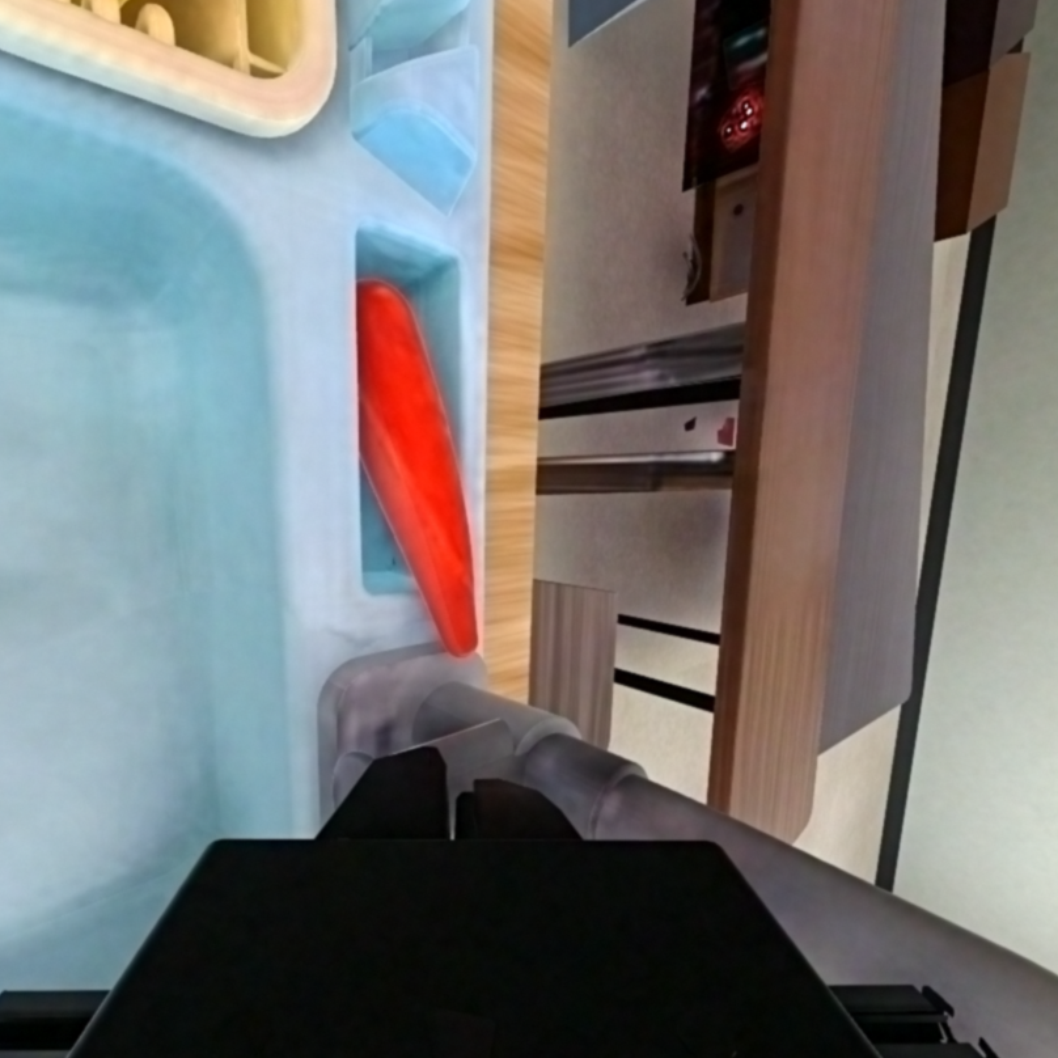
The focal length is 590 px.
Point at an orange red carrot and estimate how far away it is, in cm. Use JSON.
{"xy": [439, 544], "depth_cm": 15.7}
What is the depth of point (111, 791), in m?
0.180
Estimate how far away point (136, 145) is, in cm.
11.4
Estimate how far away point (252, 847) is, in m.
0.030
